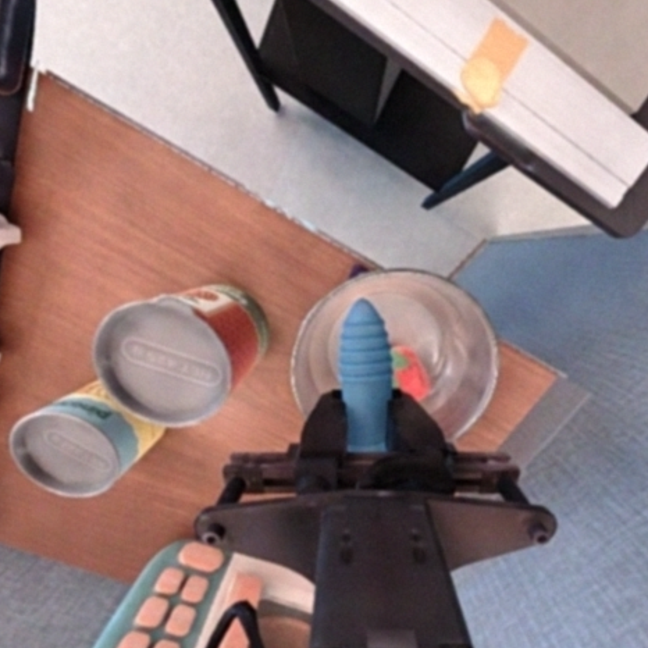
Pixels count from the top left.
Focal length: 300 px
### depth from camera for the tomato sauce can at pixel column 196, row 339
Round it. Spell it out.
sixteen centimetres

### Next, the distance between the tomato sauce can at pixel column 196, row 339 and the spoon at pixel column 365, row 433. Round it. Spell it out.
nine centimetres

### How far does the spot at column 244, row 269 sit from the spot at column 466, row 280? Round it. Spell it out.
seventy-four centimetres

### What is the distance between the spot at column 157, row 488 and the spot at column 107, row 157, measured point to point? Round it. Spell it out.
twenty-six centimetres

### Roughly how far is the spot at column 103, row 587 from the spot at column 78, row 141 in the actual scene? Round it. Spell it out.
forty centimetres

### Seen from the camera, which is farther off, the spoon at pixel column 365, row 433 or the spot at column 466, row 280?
the spot at column 466, row 280

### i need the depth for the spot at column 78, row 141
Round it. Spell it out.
twenty-two centimetres

